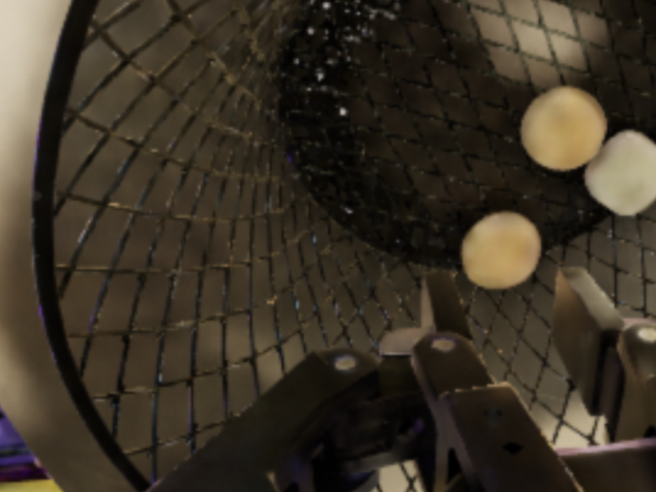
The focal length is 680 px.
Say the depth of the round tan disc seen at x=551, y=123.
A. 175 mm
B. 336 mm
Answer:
A
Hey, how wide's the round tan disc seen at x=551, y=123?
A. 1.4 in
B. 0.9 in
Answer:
B
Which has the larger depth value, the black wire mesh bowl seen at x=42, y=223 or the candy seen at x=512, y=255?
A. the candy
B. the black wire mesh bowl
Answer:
A
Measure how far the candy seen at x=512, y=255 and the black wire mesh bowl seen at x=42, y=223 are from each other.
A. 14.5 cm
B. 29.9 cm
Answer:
A
